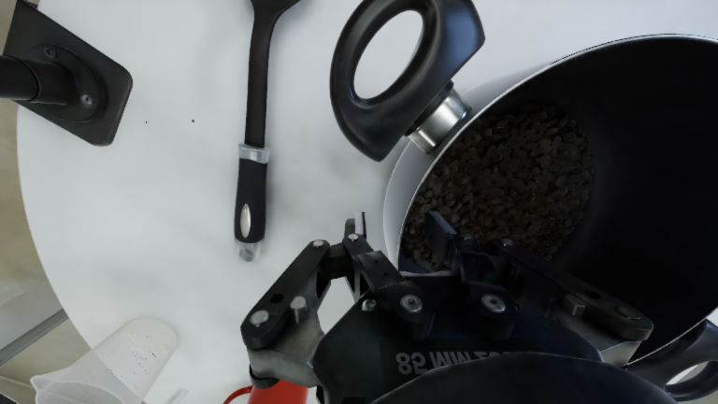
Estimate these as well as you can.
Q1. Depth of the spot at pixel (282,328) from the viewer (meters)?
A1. Approximately 0.078 m.

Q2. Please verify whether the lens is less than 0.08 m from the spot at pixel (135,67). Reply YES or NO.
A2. NO

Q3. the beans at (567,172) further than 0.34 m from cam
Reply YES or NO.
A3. NO

